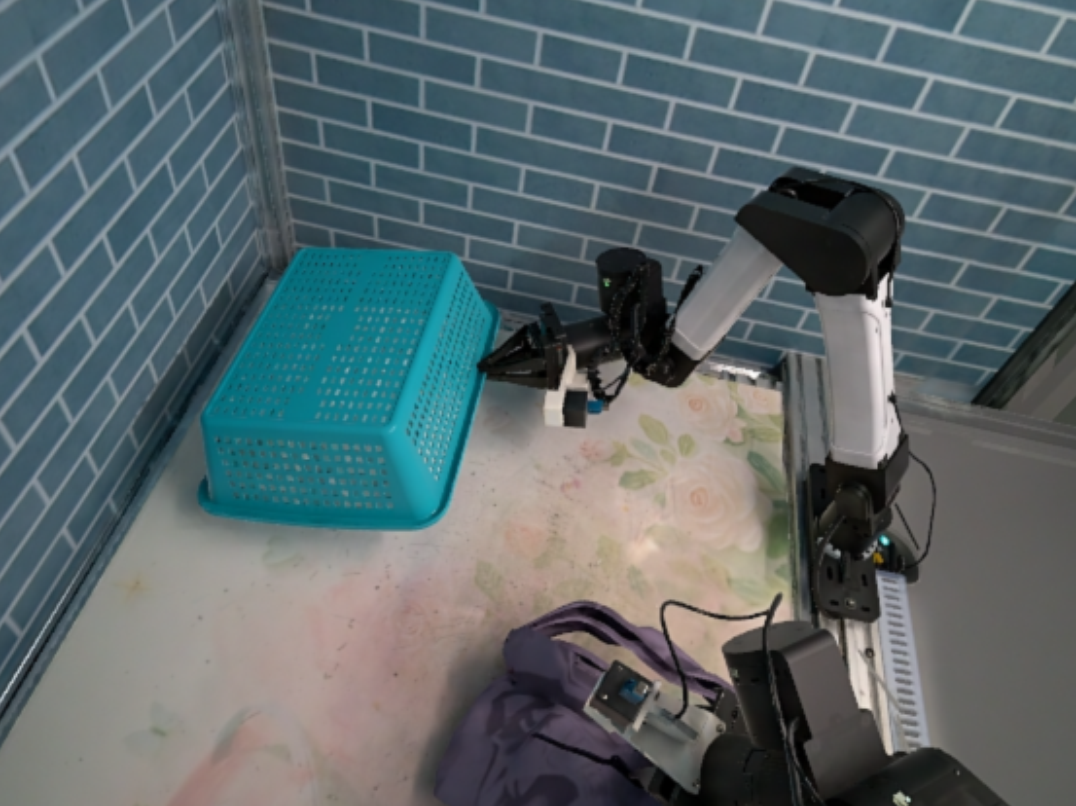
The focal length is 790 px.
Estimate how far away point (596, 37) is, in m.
0.819
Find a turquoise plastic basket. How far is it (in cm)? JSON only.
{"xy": [405, 483], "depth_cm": 74.7}
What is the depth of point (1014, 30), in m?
0.764
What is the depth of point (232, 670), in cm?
73.0
